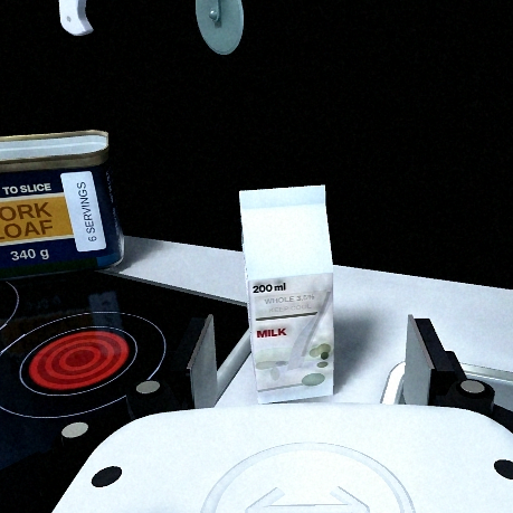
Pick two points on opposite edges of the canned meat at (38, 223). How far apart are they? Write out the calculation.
Real span ≈ 9.8 cm
Endpoints: (28, 135), (45, 275)
Apparent span = √((45 - 28)² + (275 - 135)²) = 141 px
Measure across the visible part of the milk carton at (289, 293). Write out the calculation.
Real span ≈ 3.8 cm
Endpoints: (247, 297), (332, 290)
Apparent span = √((332 - 247)² + (297 - 290)²) = 85 px
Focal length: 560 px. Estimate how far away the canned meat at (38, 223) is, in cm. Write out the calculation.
Distance from the camera = focal length × real span / apparent span = 560 × 9.8 / 141 = 38.9 cm
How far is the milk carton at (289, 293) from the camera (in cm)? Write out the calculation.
Distance from the camera = focal length × real span / apparent span = 560 × 3.8 / 85 = 25.0 cm
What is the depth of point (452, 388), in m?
0.16
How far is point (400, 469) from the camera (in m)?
0.11
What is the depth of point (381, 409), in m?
0.13
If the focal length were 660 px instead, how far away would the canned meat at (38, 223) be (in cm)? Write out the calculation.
Distance from the camera = focal length × real span / apparent span = 660 × 9.8 / 141 = 45.9 cm
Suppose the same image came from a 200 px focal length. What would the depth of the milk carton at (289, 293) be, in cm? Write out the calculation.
Distance from the camera = focal length × real span / apparent span = 200 × 3.8 / 85 = 8.9 cm
